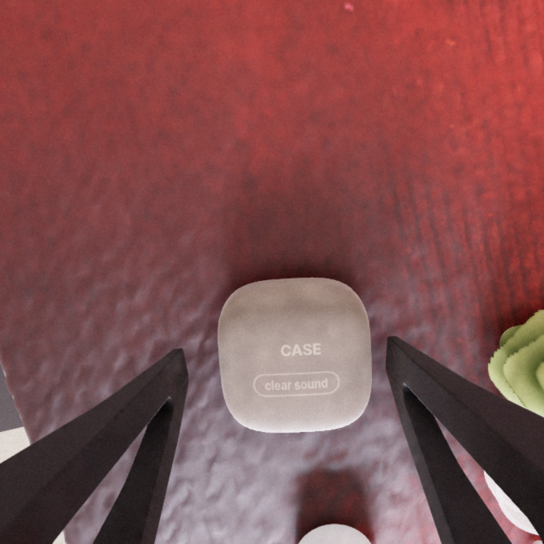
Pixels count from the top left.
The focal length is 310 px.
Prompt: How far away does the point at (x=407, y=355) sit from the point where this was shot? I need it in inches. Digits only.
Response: 3.6

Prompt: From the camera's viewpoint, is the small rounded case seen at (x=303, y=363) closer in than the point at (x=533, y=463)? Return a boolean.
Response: false

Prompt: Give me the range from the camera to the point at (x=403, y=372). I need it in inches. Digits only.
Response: 3.7

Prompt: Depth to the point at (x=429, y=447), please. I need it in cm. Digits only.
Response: 9.0

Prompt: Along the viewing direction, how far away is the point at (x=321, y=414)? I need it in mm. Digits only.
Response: 105

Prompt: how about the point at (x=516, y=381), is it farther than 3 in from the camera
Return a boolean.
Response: true

